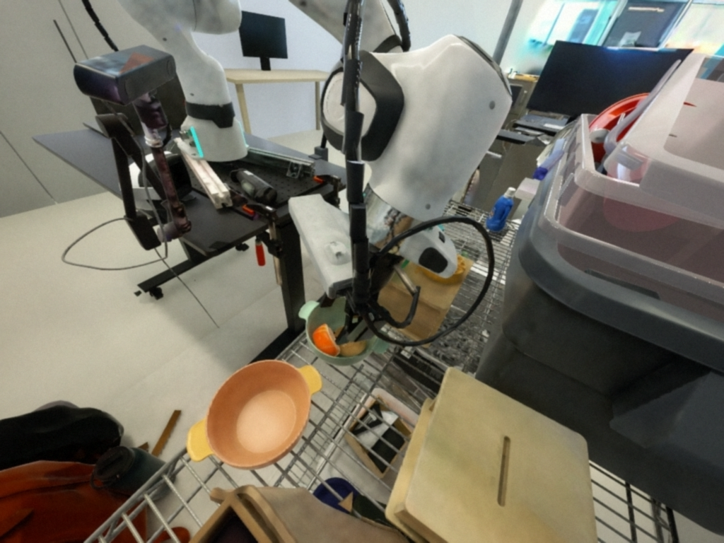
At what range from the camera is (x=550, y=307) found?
23.9 cm

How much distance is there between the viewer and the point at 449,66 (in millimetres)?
186

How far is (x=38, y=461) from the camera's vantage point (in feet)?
2.039

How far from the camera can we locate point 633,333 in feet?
0.618

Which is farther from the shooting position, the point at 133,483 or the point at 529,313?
the point at 133,483

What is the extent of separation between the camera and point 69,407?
0.764 m

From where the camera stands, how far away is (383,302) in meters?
0.456

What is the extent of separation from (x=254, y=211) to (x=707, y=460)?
0.725m

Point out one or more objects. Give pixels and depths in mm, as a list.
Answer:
- peach bowl (271,403): 349 mm

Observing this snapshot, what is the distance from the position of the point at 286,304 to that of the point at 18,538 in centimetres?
74.9

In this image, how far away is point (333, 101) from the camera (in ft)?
0.793

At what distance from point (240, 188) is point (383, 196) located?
621mm

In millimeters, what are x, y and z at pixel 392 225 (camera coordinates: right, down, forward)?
(30, -46, 247)

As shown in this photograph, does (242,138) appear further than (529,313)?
Yes

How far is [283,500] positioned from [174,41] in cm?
85.9

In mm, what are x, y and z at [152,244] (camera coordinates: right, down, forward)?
(-484, -61, 578)

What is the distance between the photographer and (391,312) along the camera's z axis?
18.07 inches

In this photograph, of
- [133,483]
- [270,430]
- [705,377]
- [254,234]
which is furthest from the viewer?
[133,483]
